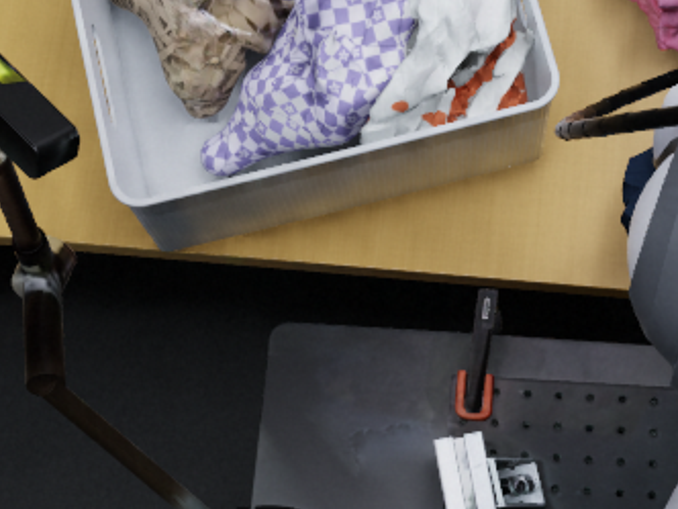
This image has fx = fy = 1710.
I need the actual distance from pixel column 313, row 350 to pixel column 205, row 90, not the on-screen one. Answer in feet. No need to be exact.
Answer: 1 foot.
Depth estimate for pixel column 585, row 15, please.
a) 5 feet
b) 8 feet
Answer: a
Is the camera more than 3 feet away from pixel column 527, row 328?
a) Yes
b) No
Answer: a
